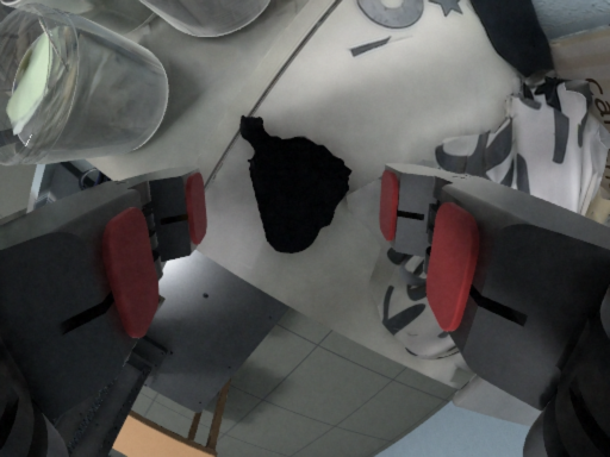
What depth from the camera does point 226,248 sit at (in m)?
0.206

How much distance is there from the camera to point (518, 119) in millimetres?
166

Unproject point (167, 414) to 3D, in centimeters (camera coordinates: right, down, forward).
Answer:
(-78.6, 106.5, 129.7)

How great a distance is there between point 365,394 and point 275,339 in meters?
0.564

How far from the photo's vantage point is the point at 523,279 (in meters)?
0.048

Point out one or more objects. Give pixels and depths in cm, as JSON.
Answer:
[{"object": "grey ring", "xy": [374, 13], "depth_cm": 15.5}, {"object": "black fabric strip", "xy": [512, 30], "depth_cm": 14.4}]

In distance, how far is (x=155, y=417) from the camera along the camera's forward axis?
4.300ft

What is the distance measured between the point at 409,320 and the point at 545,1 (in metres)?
0.277

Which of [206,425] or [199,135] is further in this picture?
[206,425]

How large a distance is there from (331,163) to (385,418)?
1.643 meters

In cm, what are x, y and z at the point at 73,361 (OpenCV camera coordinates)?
(-5.2, 3.0, 4.6)

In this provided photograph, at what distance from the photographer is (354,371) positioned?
3.913 feet

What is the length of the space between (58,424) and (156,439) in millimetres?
521

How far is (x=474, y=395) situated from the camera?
19.1 centimetres

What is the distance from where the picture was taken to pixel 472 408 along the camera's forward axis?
0.198 metres

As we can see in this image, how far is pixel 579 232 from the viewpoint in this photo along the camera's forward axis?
0.040 metres

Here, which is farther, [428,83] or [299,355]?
[299,355]

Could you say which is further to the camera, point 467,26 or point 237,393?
point 237,393
